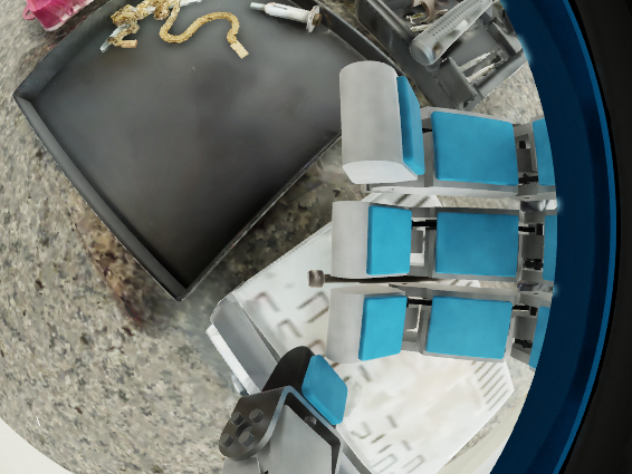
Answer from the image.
Prompt: Is the anchor bolt at column 299, row 13 less than 40 centimeters away from where the picture was taken? Yes or no?
Response: Yes

Prompt: what is distance of the tangled braided strand at column 149, row 2 to the camera
(in centimetres) Just the number.
Response: 16.8

Prompt: Estimate the distance between the camera and the spot at column 498, row 51. (in centimetres) Just the number.
Response: 22.9

Prompt: Please verify whether the lens is less than 30 centimeters from the black tray at column 145, row 161. Yes or no?
Response: Yes

Prompt: which one closer to camera, the spot at column 510, row 267 or the spot at column 313, row 199?
Response: spot at column 510, row 267

Prompt: At what distance from the camera does the spot at column 159, row 329 appear in centimetres? Just the number.
Response: 17.9

Prompt: Could you estimate how far the spot at column 175, row 206 is from the camera in centimetres? Just the number.
Response: 18.2

